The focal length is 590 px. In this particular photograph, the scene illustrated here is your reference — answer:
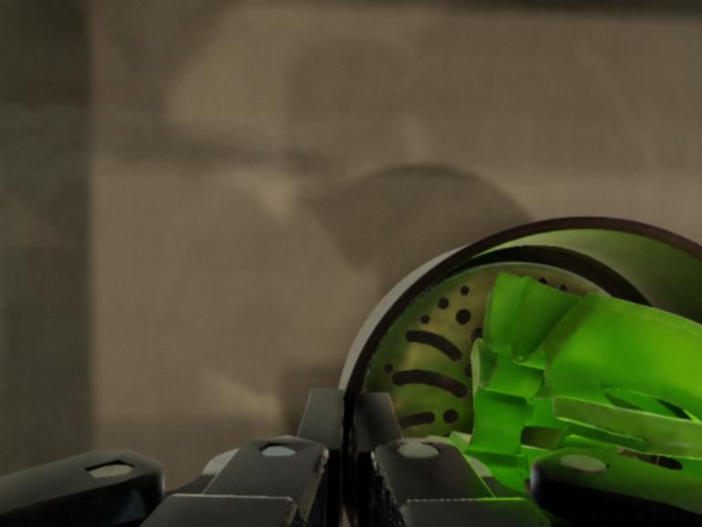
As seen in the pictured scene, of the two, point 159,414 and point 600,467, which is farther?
point 159,414

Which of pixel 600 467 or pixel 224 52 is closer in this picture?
pixel 600 467

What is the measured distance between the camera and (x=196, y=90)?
15.0 cm

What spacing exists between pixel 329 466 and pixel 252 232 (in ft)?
0.275

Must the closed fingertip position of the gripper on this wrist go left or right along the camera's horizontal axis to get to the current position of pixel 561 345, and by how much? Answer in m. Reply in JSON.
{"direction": "right", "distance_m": 0.035}

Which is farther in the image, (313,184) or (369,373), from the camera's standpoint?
(313,184)

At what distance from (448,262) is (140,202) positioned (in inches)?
3.42

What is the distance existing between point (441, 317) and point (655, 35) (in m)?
0.098

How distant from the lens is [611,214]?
0.520 feet

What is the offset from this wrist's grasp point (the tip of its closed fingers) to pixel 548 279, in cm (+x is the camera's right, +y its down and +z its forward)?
(4.5, -3.2, 1.7)

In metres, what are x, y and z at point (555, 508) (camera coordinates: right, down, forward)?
(0.022, 0.027, 0.064)

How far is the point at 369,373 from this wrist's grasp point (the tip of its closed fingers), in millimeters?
18

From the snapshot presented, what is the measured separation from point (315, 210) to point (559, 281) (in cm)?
6.3

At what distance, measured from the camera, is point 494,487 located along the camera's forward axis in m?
0.077

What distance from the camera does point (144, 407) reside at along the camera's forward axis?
15.3 cm

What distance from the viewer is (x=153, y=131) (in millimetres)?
149

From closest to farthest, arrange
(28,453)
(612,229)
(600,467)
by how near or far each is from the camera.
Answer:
(600,467), (612,229), (28,453)

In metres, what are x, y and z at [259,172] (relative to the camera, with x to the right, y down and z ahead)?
(-0.024, -0.023, 0.152)

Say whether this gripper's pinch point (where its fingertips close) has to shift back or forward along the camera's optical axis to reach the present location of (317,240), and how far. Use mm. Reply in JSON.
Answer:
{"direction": "forward", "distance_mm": 36}

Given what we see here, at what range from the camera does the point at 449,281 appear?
0.132 meters

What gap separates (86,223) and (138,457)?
0.313 feet

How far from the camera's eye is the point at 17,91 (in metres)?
0.147

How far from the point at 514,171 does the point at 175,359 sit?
0.102 metres

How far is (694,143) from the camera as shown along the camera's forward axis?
159 millimetres

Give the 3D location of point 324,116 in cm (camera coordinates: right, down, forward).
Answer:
(-0.7, -3.8, 15.2)

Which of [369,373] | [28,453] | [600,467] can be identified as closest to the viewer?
[600,467]

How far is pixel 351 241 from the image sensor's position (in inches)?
6.07
